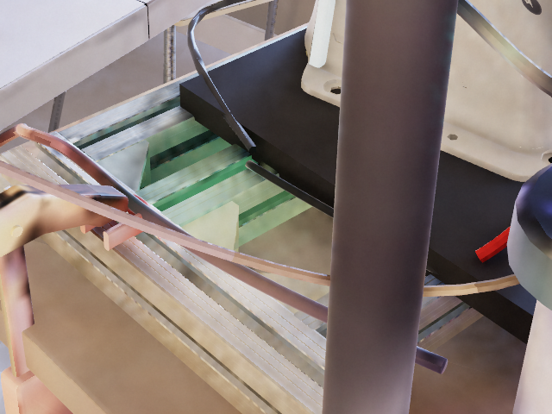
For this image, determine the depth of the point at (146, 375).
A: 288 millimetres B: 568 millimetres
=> B
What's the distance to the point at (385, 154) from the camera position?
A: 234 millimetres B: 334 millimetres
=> B
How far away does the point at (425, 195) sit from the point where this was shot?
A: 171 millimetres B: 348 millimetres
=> B
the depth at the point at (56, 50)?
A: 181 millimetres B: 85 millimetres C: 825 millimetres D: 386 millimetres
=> C
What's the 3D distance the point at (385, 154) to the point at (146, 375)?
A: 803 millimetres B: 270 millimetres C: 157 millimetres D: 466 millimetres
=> B
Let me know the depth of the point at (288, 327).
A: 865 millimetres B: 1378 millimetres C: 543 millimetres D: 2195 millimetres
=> C
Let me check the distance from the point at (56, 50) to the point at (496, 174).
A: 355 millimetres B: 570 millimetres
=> A
